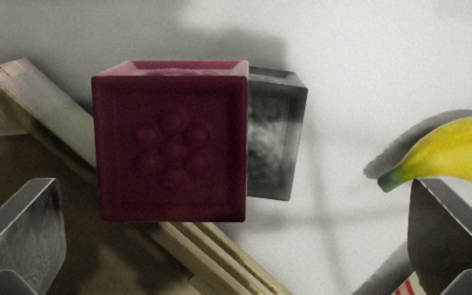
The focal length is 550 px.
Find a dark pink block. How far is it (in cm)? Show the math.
Pixel: (176, 153)
Edge pixels: (95, 141), (247, 141)
Size in pixels = 247 - 95 = 152 px
Actual size ~ 5.3 cm
Distance = focal length * actual size / size in pixels = 550 * 5.3 / 152 = 19.2 cm
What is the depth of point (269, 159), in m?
0.253
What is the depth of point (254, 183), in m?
0.256
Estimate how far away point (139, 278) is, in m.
0.320
